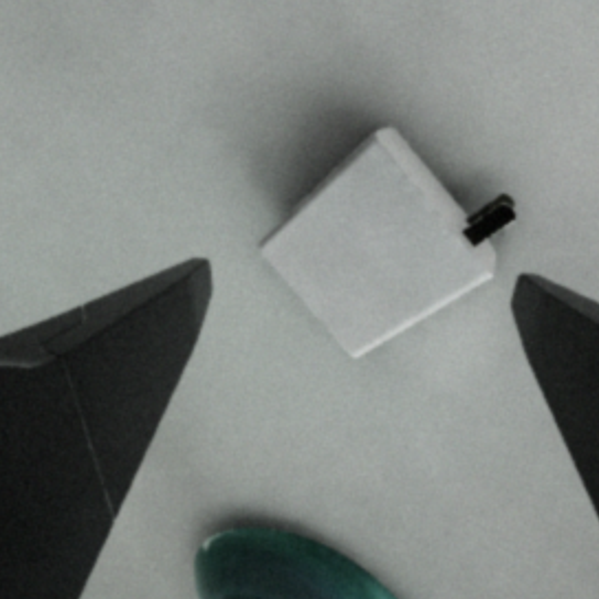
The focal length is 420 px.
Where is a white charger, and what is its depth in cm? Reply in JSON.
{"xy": [404, 269], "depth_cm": 13.8}
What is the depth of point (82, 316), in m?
0.071
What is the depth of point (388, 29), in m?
0.138
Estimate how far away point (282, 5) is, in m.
0.147
